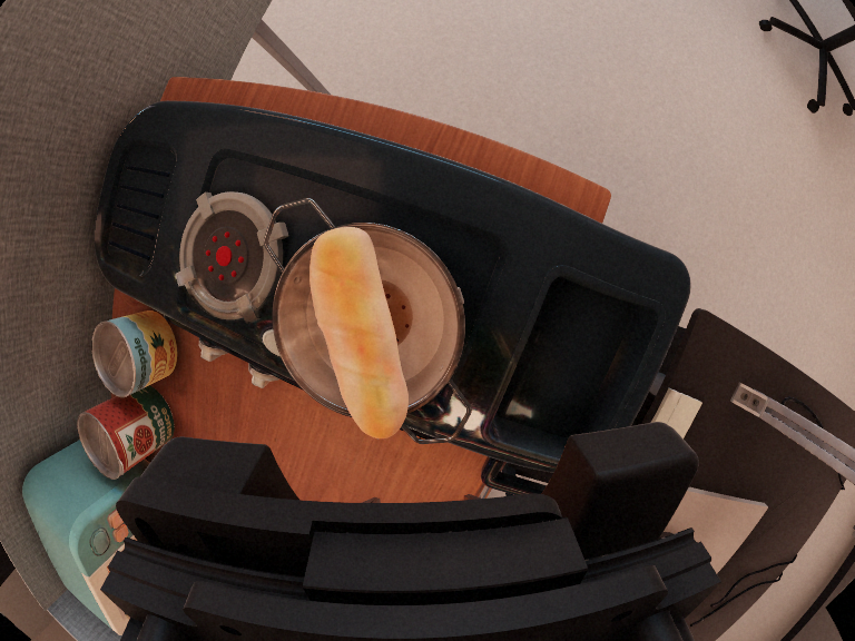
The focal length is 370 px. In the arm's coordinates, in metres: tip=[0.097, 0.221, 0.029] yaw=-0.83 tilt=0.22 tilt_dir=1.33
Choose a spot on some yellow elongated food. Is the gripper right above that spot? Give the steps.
Yellow elongated food: pixel (385, 402)
Going straight down, the gripper lands at: (434, 431)
Gap right in the picture ≈ -0.017 m
Gap up in the picture ≈ 0.042 m
Picture right, in the arm's axes = (cos(yaw), sin(yaw)) = (cos(-0.83), sin(-0.83)) = (0.675, -0.738)
Picture up, in the arm's axes = (-sin(yaw), cos(yaw)) = (0.738, 0.675)
Move = gap right * picture right + gap up * picture up = -0.017 * (0.675, -0.738) + 0.042 * (0.738, 0.675) = (0.020, 0.041) m
Target = tip + move = (0.097, 0.221) + (0.020, 0.041) = (0.117, 0.262) m
Distance to move = sqrt(0.020^2 + 0.041^2) = 0.046 m
Lined up (within 0.02 m)? 0.046 >= 0.02, so no
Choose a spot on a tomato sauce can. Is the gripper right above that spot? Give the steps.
Tomato sauce can: pixel (125, 424)
Going straight down, the gripper lands at: (434, 431)
Gap right in the picture ≈ -0.263 m
Gap up in the picture ≈ -0.017 m
Picture right, in the arm's axes = (cos(yaw), sin(yaw)) = (cos(-0.83), sin(-0.83)) = (0.675, -0.738)
Picture up, in the arm's axes = (-sin(yaw), cos(yaw)) = (0.738, 0.675)
Move = gap right * picture right + gap up * picture up = -0.263 * (0.675, -0.738) + (-0.017) * (0.738, 0.675) = (-0.190, 0.183) m
Target = tip + move = (0.097, 0.221) + (-0.190, 0.183) = (-0.093, 0.404) m
Distance to move = sqrt((-0.190)^2 + 0.183^2) = 0.264 m
Lined up (within 0.02 m)? 0.264 >= 0.02, so no
